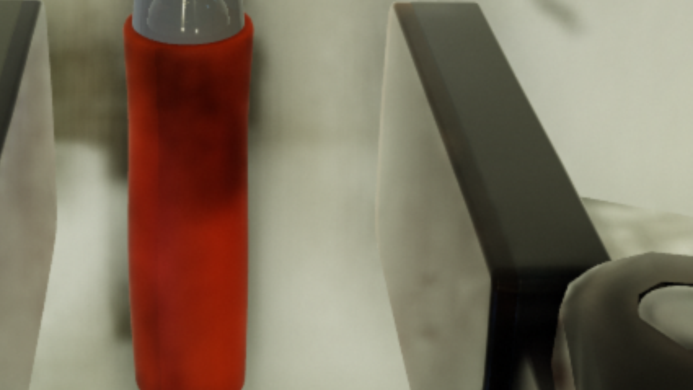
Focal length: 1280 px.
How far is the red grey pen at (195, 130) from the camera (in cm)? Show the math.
Actual size ≈ 1.0 cm
Endpoints: (129, 130), (247, 130)
Size in pixels = 247 - 129 = 118 px
Distance from the camera = focal length · actual size / size in pixels = 1280 · 1.0 / 118 = 10.8 cm
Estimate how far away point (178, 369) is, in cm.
12.0
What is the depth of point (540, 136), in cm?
7.8
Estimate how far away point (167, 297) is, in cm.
11.7
